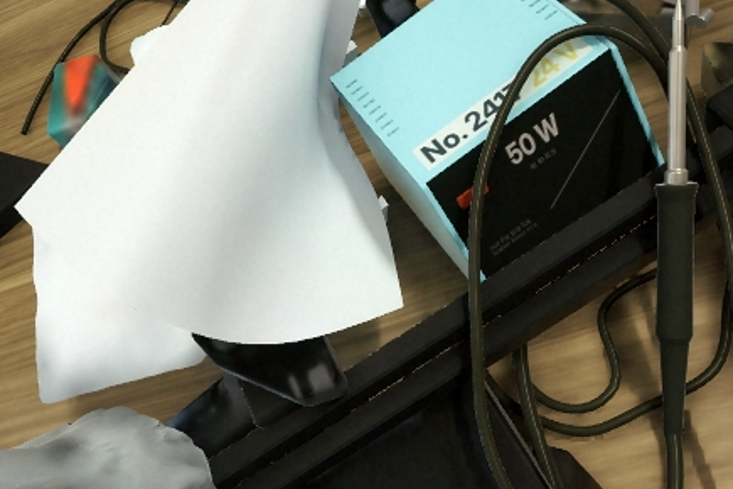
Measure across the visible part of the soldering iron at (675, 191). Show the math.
Physical span ≈ 18.7 cm
Edge pixels: (675, 0), (675, 435)
Span in pixels = 435 - 0 = 435 px
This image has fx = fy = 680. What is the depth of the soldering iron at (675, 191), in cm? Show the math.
Distance from the camera = focal length · physical span / span in pixels = 680 · 18.7 / 435 = 29.2 cm
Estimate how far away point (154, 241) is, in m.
0.245
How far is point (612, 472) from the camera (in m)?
0.328
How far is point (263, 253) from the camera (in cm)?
28.3
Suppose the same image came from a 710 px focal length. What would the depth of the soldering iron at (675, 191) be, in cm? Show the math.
Distance from the camera = focal length · physical span / span in pixels = 710 · 18.7 / 435 = 30.5 cm
